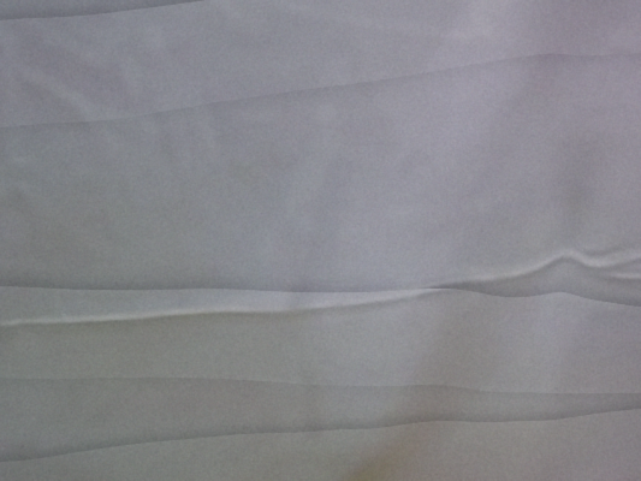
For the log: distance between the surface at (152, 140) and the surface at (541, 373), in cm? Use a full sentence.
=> In the real scene, the surface at (152, 140) and the surface at (541, 373) are separated by 24 centimetres, point to point.
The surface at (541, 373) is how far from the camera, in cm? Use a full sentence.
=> The camera depth at the surface at (541, 373) is 142 centimetres.
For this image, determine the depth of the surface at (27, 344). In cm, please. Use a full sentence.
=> Along the camera's viewing axis, the surface at (27, 344) is 140 centimetres out.
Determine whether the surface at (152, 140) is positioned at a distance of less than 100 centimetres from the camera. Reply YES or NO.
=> NO
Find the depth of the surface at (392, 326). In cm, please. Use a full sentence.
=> The estimated depth of the surface at (392, 326) from the camera is 140 centimetres.
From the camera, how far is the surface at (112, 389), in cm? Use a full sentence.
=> The z-distance from the camera to the surface at (112, 389) is 142 centimetres.
